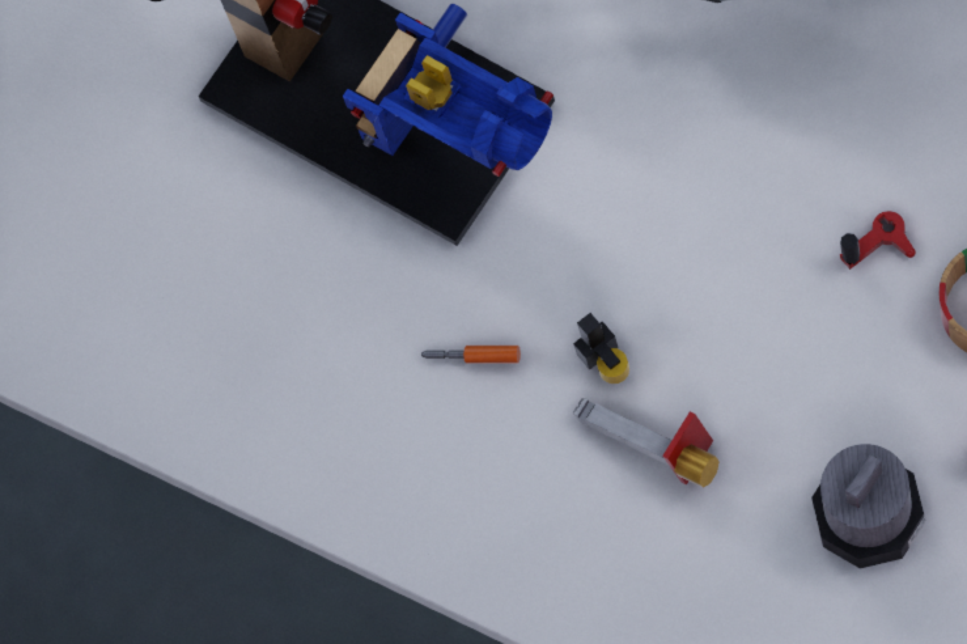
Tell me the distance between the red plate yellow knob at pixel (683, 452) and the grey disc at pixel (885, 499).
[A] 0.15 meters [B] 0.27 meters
[A] 0.15 meters
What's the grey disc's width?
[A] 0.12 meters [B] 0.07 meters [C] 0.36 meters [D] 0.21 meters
[B] 0.07 meters
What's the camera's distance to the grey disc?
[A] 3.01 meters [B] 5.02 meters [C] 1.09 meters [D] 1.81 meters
[A] 3.01 meters
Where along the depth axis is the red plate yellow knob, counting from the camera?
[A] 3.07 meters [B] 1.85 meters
[A] 3.07 meters
